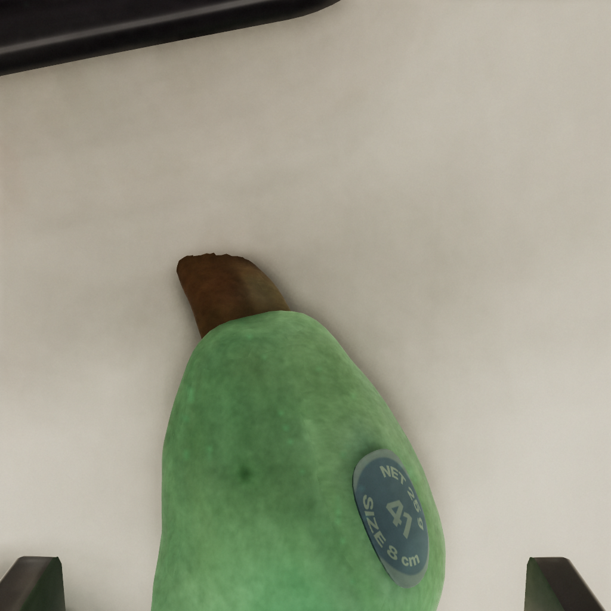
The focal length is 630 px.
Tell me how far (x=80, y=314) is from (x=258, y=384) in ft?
0.201

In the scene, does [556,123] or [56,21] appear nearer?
[56,21]

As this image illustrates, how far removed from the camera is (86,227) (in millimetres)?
155

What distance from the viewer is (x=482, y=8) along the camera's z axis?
5.72 inches

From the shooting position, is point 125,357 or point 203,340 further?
point 125,357

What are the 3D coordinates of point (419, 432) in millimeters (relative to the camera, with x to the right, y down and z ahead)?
(30, 33, 164)

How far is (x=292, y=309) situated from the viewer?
0.158 meters

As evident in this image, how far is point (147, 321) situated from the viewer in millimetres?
159

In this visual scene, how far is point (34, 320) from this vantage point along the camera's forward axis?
0.523ft

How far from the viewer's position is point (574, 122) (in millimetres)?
150

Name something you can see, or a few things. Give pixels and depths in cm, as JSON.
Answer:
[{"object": "green toy pear", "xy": [343, 474], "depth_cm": 11.7}]

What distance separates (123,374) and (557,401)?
0.369ft

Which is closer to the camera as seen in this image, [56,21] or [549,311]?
[56,21]

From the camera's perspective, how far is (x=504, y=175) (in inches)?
5.98

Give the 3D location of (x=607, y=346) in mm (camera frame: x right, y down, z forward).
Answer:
(77, 10, 159)

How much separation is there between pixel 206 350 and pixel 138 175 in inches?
2.02

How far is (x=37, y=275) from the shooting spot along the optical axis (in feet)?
0.517

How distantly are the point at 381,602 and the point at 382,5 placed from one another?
0.417ft
